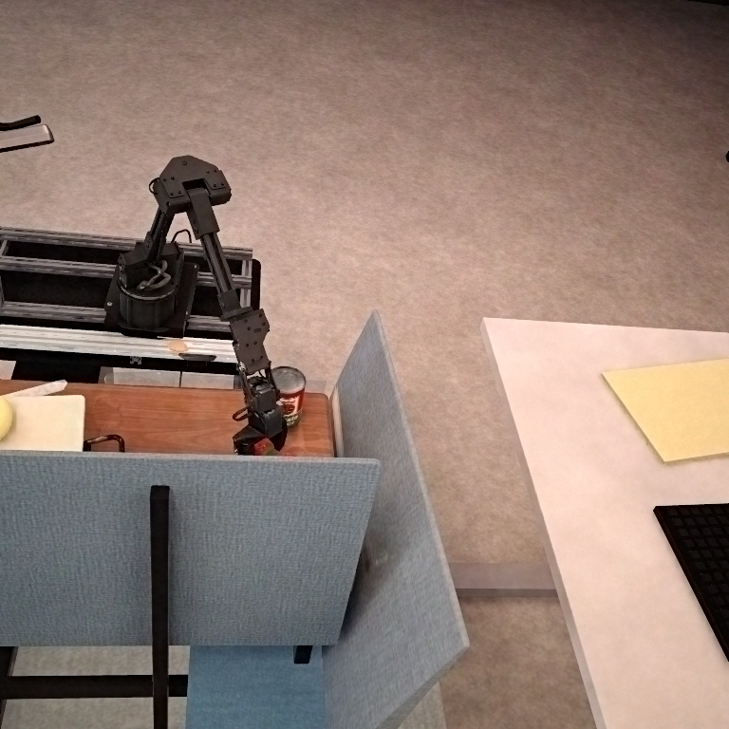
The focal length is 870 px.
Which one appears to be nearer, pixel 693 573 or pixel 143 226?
pixel 693 573

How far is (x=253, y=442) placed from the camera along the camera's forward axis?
127.0cm

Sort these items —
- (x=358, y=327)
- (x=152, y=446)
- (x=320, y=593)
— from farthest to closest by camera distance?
(x=358, y=327)
(x=152, y=446)
(x=320, y=593)

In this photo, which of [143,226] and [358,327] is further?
[143,226]

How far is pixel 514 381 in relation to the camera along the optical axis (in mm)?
1481

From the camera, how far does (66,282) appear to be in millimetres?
1635

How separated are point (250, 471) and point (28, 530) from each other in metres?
0.277

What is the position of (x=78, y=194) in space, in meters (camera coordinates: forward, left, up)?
(2.967, 0.981, 0.584)

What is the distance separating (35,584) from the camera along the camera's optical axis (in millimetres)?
1086

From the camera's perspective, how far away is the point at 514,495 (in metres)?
2.256

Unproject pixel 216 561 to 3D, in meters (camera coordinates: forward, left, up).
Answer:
(1.088, 0.186, -0.248)

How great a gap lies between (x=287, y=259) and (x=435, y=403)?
766mm

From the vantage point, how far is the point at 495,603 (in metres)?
2.000

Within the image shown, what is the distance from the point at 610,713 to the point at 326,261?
2.046m

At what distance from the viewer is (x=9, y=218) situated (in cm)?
280.2

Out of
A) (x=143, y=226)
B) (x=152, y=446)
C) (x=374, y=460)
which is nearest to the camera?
(x=374, y=460)

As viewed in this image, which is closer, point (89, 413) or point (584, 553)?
point (584, 553)

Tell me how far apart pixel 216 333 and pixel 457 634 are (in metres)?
0.789

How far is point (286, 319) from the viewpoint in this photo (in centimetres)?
264.2

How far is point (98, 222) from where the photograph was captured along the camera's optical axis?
286.2 cm

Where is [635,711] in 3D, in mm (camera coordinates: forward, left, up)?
(1058, -331, -424)

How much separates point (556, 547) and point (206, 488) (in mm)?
525

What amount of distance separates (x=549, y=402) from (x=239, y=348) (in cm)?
54.7
